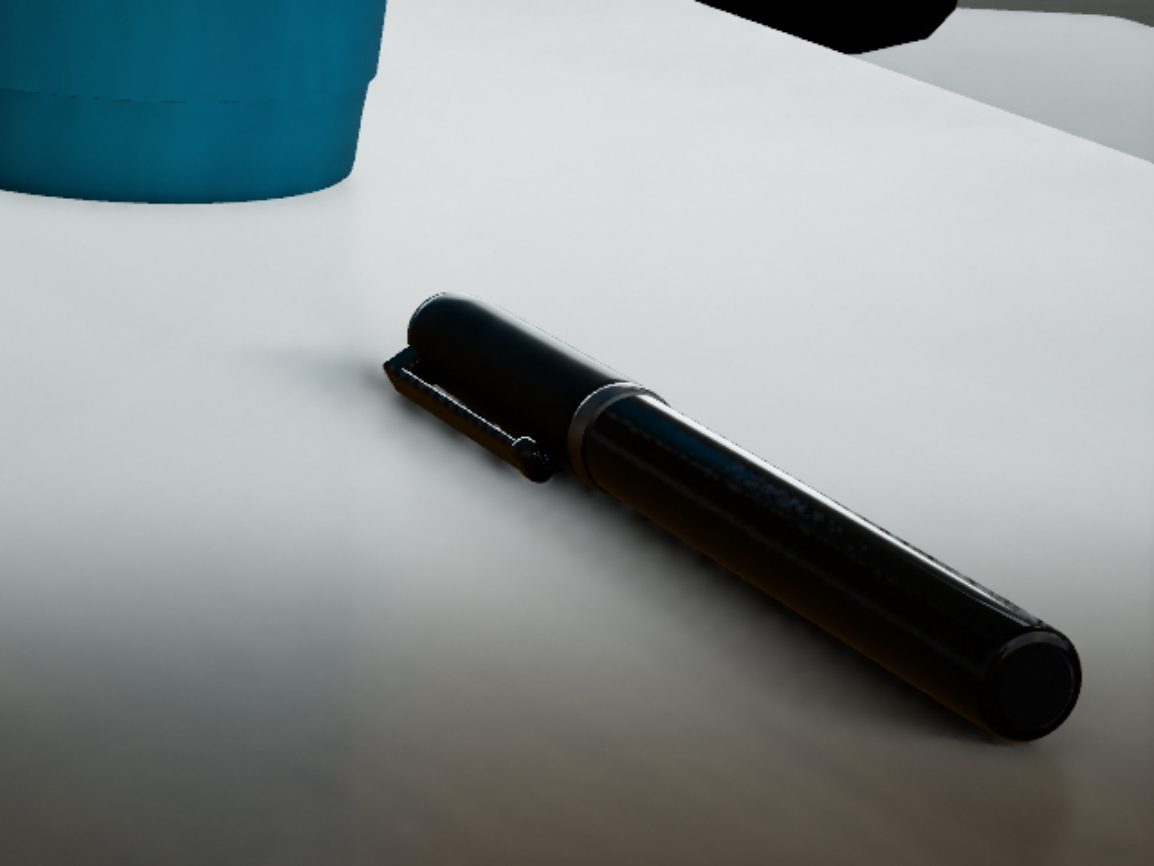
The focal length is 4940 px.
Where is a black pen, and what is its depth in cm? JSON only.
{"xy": [631, 430], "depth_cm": 50.2}
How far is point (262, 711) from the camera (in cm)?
43.1
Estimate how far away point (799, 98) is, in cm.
77.1
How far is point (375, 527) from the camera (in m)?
0.496
